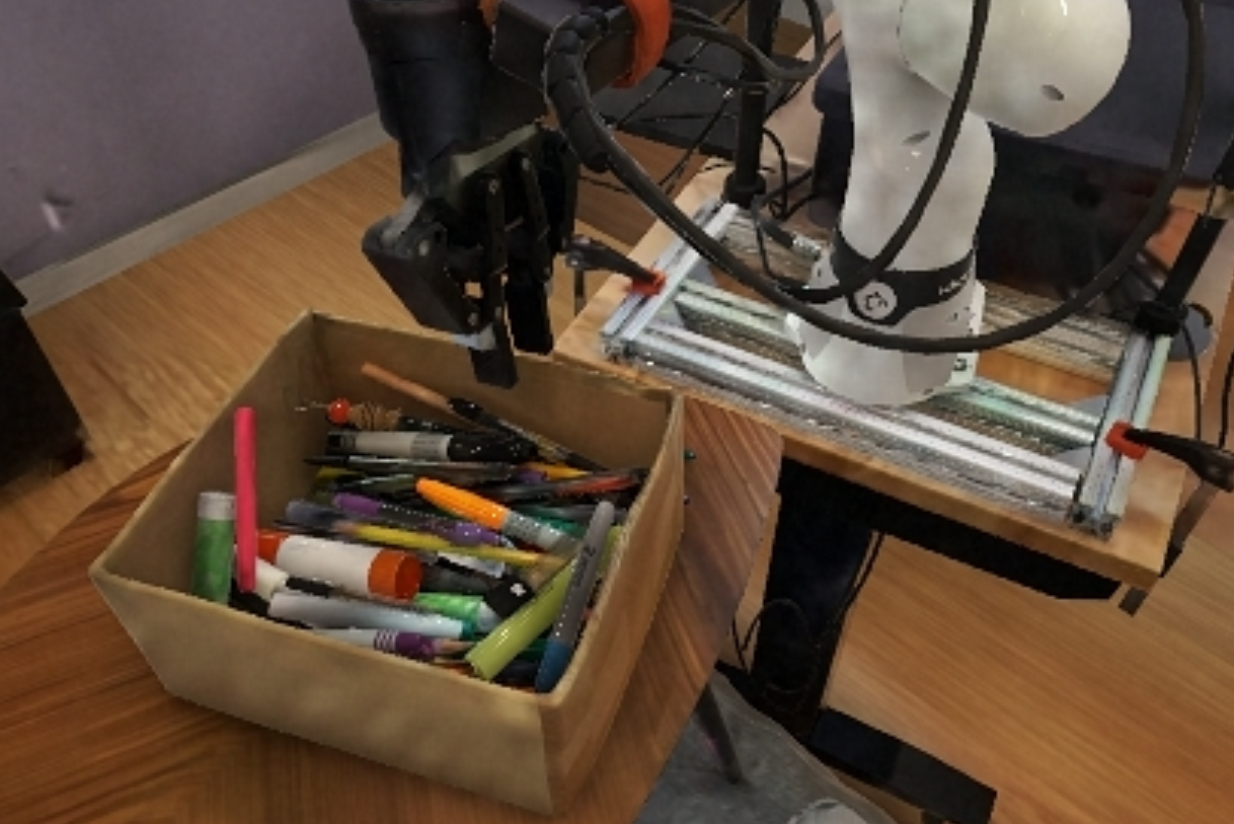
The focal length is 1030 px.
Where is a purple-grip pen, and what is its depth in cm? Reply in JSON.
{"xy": [460, 533], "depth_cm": 52.8}
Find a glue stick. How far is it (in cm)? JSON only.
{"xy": [387, 570], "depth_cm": 53.3}
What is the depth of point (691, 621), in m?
0.582
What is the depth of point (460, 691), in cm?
43.8
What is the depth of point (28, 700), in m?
0.544
